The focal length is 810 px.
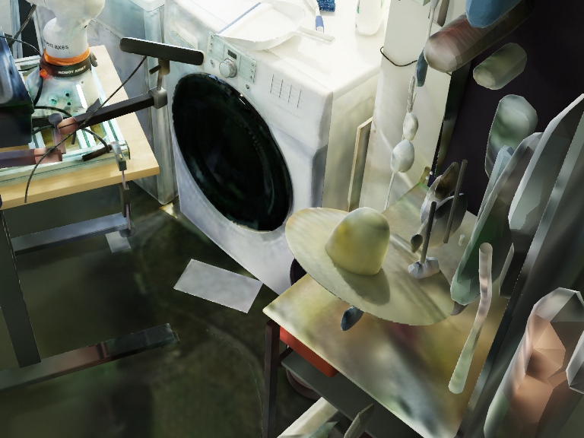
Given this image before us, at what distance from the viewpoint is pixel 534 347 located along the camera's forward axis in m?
1.05

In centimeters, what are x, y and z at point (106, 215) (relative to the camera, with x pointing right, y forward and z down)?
(-73.7, 322.7, -1.4)

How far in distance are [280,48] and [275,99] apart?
5.85 inches

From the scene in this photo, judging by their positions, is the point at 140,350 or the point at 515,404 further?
the point at 140,350

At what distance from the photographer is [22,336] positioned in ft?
8.23

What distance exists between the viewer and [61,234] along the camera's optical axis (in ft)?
9.92

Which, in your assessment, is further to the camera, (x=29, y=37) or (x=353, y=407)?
(x=29, y=37)

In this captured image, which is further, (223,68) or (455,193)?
(223,68)

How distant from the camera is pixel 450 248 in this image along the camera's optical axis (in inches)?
75.26

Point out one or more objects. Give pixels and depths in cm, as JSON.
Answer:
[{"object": "white bottle", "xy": [366, 17], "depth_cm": 232.5}, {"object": "white dustpan", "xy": [258, 27], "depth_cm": 236.1}, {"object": "straw hat", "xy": [365, 259], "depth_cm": 156.5}]

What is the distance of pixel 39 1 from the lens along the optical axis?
2.04 metres

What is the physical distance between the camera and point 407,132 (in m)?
1.80

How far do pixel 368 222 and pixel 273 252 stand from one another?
1.22 meters

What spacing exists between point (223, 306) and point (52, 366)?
0.64 metres

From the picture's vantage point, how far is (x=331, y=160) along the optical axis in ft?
7.80

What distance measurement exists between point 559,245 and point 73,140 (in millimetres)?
1333

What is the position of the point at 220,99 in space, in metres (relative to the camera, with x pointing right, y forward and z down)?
(-0.212, 2.433, -0.356)

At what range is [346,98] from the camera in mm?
2243
